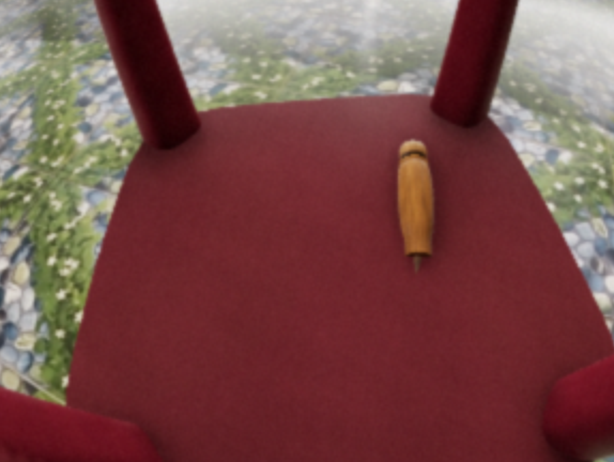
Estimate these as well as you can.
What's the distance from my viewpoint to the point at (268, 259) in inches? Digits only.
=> 9.5
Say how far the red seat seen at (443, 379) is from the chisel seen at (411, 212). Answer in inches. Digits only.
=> 3.8
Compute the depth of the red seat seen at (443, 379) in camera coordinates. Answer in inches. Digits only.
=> 7.6
